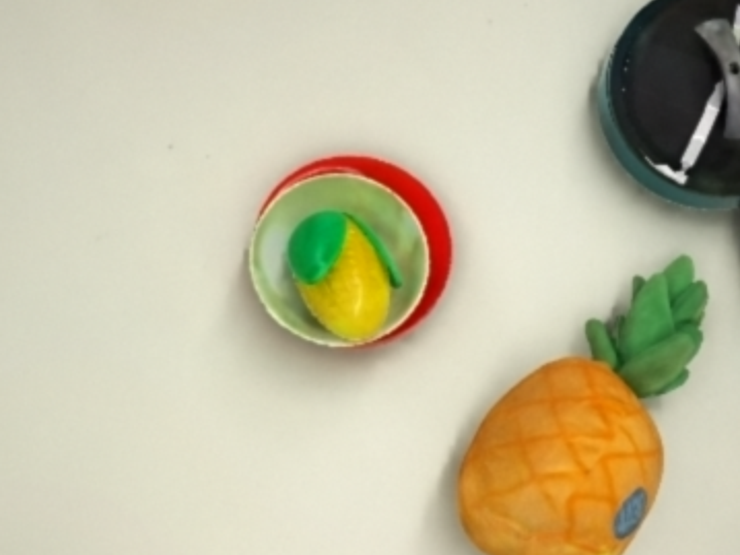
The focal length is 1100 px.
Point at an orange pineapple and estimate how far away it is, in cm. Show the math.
Pixel: (536, 456)
Opposite edges: (482, 420), (659, 486)
Size in pixels = √((659 − 482)² + (486 − 420)²) = 189 px
Physical size ≈ 8.1 cm
Distance = focal length × physical size ÷ size in pixels = 1100 × 8.1 ÷ 189 = 47.1 cm
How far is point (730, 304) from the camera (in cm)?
55.6
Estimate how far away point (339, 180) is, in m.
0.513
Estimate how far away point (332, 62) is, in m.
0.568
